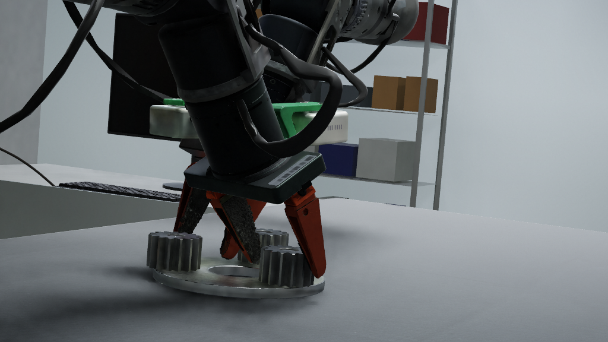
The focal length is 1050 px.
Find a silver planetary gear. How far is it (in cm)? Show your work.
Position in the image: (162, 249)
Edges: (147, 249), (201, 253)
Apparent size = sqrt((201 - 147)^2 + (253 - 249)^2) = 54 px
Physical size: about 4.2 cm
Distance from the camera = focal length * physical size / apparent size = 1050 * 4.2 / 54 = 81.7 cm
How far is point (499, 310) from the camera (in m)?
0.81
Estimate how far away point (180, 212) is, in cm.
90.4
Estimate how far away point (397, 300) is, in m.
0.82
